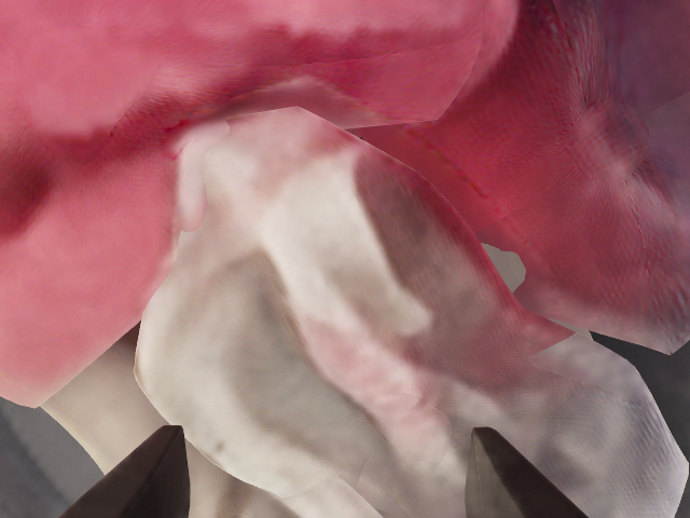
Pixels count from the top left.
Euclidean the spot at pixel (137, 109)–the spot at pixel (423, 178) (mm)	42
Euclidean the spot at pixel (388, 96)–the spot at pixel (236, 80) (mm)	24
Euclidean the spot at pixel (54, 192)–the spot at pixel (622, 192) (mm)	88
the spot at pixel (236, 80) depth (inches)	4.3
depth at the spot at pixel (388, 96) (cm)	11.7
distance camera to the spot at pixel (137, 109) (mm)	106
